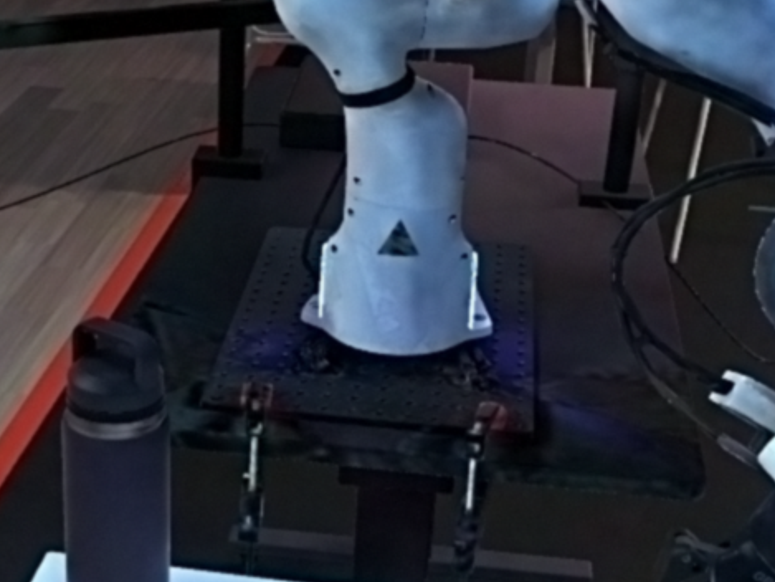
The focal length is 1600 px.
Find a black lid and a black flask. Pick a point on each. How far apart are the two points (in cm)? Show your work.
Black lid: pixel (101, 382), depth ≈ 121.4 cm
Black flask: pixel (131, 524), depth ≈ 125.9 cm
Difference across the image ≈ 11.3 cm
Depth difference = 125.9 − 121.4 = 4.5 cm
Total distance = √(difference across the image² + depth difference²) = √(11.3² + 4.5²) = 12.2 cm
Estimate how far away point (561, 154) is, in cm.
215.8
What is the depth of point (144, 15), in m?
1.456
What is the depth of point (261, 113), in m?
2.287
